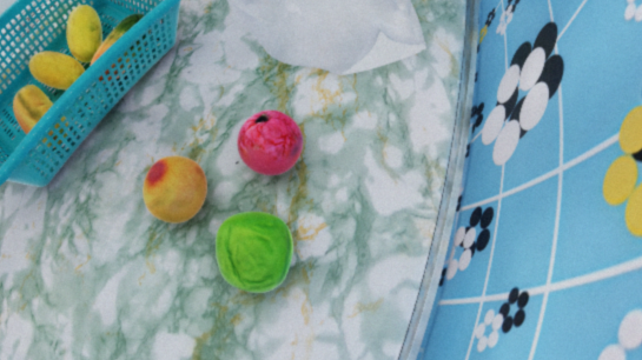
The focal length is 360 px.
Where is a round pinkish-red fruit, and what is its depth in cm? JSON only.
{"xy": [275, 150], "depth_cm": 34.3}
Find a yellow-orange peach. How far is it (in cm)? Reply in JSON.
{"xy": [179, 184], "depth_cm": 31.8}
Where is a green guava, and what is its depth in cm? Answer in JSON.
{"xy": [263, 247], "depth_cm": 28.8}
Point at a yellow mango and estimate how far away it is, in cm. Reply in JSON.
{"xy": [85, 27], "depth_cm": 41.6}
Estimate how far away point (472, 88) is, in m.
0.504
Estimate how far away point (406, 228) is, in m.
0.379
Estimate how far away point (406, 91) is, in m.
0.466
